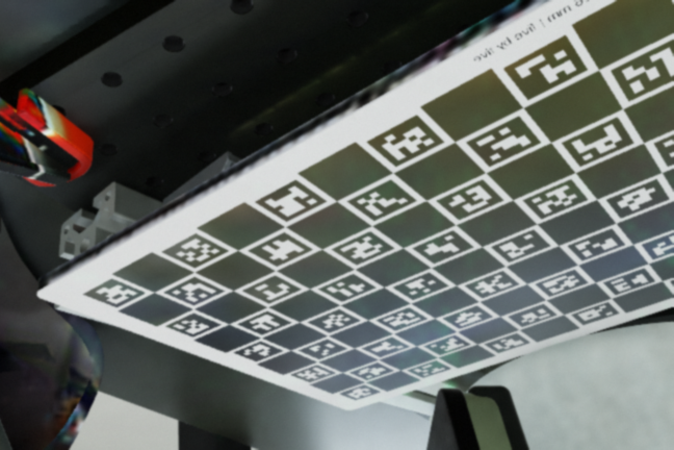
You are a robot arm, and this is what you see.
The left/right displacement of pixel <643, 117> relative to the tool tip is 10.6 centimetres to the right.
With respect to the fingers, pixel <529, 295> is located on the right.
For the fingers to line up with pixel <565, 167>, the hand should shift 9.2 centimetres to the right.
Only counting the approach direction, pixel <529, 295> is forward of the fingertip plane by 14.8 centimetres.
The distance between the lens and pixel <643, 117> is 19.8 centimetres.
